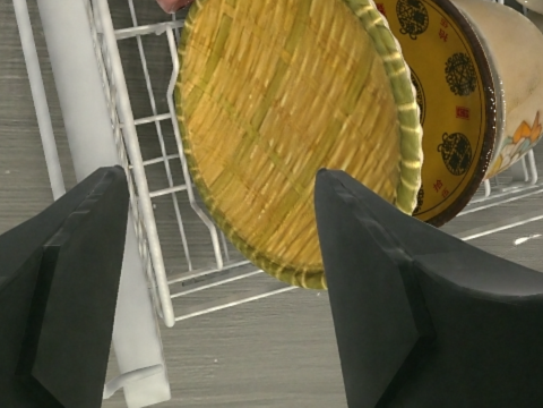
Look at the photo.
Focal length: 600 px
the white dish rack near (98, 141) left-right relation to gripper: left
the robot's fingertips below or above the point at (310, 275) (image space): above
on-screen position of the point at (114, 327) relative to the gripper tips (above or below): below
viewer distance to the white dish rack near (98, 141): 19 cm
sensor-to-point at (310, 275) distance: 32 cm
